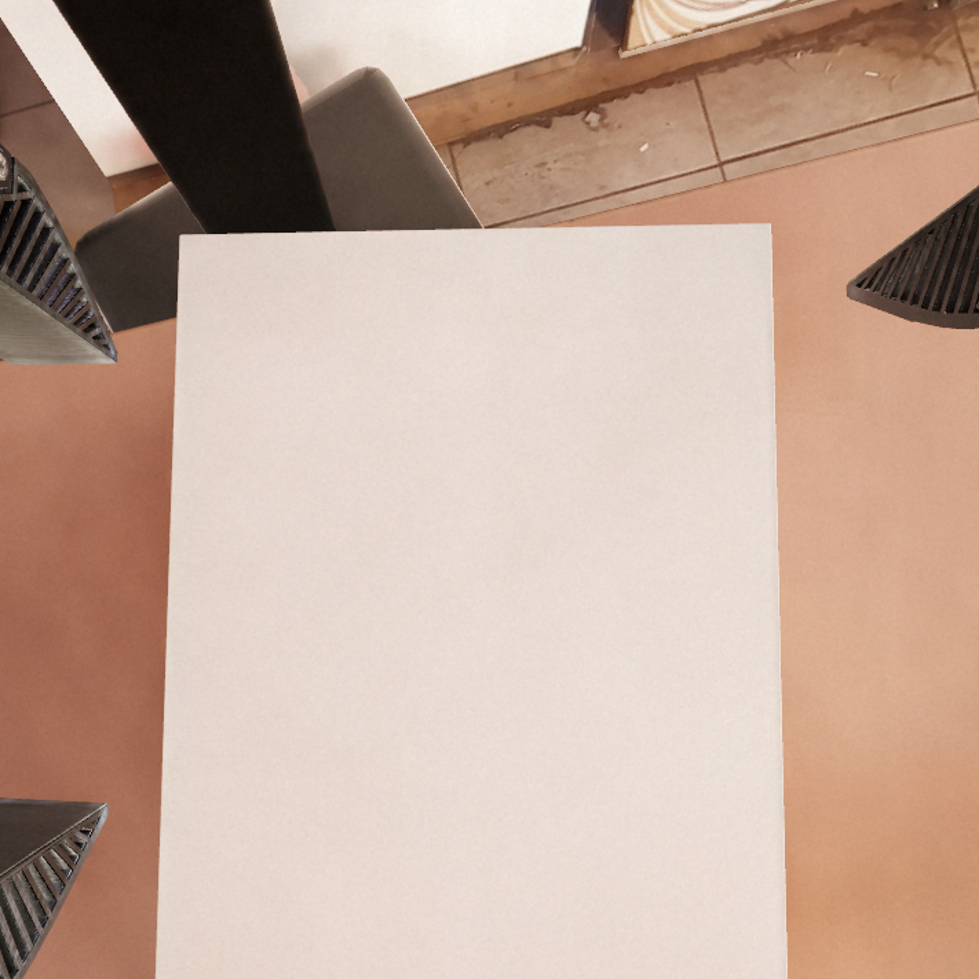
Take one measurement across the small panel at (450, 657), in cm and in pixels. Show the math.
True span ~ 14.7 cm
Edges: (165, 657), (780, 657)
Apparent span = 780 - 165 = 615 px
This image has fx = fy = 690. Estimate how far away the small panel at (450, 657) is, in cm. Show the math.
Depth = focal length * true span / apparent span = 690 * 14.7 / 615 = 16.5 cm
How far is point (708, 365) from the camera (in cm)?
16.7
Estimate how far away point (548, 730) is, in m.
0.16
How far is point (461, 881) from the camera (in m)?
0.16
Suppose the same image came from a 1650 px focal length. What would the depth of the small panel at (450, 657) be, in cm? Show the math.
Depth = focal length * true span / apparent span = 1650 * 14.7 / 615 = 39.4 cm
